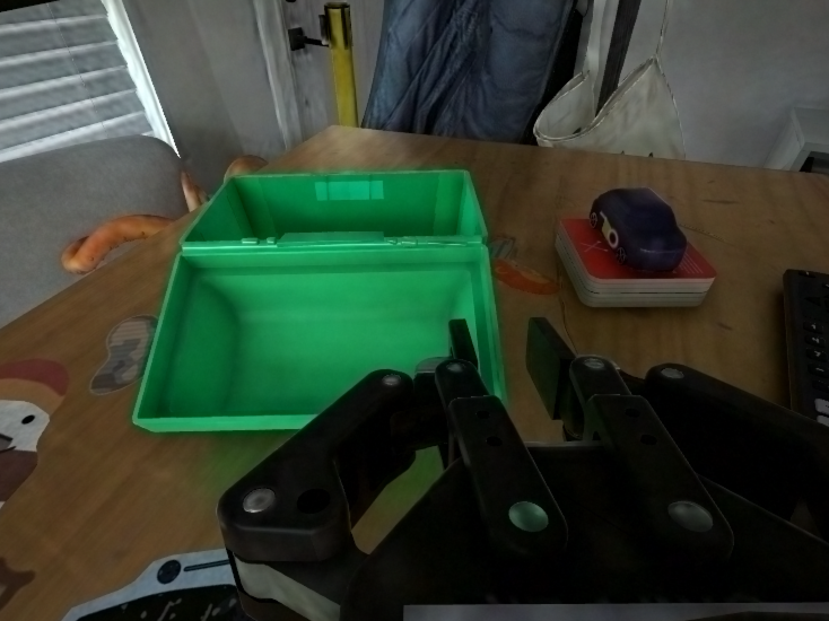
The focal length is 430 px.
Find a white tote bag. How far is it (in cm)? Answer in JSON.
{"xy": [644, 112], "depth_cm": 49.1}
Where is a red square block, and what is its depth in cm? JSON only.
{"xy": [599, 281], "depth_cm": 23.6}
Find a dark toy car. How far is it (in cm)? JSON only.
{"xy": [633, 239], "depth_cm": 23.1}
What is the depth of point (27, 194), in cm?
86.1
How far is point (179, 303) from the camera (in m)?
0.185
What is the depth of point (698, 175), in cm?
38.6
